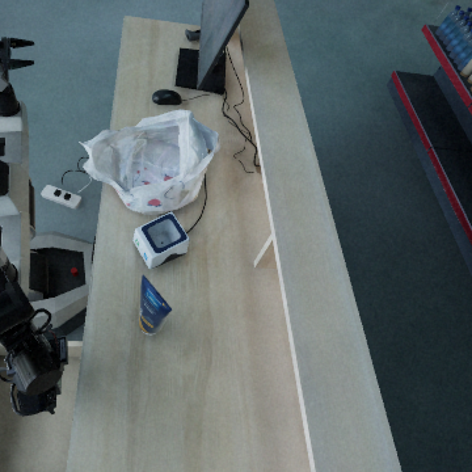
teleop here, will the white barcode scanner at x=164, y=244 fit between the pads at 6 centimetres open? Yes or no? no
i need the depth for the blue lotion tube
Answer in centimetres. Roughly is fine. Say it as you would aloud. eighty centimetres
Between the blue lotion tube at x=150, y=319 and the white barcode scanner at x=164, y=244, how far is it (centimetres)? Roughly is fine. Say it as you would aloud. twenty-one centimetres
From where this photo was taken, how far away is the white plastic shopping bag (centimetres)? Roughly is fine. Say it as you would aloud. one hundred fifteen centimetres
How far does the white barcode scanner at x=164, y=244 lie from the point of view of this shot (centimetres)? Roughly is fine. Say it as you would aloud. ninety-five centimetres
